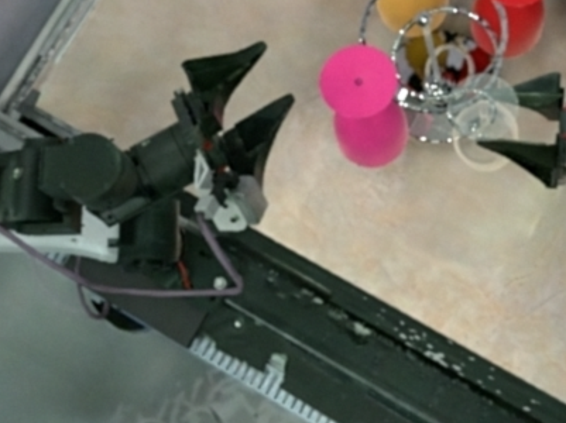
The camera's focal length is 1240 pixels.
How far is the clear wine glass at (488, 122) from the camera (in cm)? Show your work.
Actual size ≈ 6.2 cm
Edge pixels: (453, 122), (516, 122)
Size in the image = 516 − 453 = 63 px
Depth = focal length × actual size ÷ size in the image = 1240 × 6.2 ÷ 63 = 122.0 cm
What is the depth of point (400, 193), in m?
1.472
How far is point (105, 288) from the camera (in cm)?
110.7
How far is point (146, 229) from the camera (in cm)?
133.1
